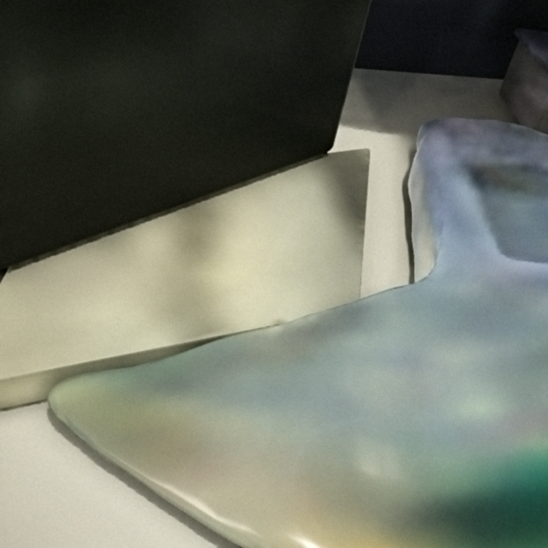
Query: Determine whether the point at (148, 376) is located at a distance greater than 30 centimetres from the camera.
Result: nope
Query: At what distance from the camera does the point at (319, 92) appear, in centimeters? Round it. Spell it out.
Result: twenty-nine centimetres
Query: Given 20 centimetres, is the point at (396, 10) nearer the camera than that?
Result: nope
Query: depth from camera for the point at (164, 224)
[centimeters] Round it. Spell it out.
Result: twenty-six centimetres
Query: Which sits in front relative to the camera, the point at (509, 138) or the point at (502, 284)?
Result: the point at (502, 284)
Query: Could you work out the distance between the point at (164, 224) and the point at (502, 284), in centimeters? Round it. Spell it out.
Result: eleven centimetres
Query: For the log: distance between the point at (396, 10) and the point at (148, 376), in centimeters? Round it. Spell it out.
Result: twenty-eight centimetres
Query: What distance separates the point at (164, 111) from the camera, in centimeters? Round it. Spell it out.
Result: twenty-four centimetres
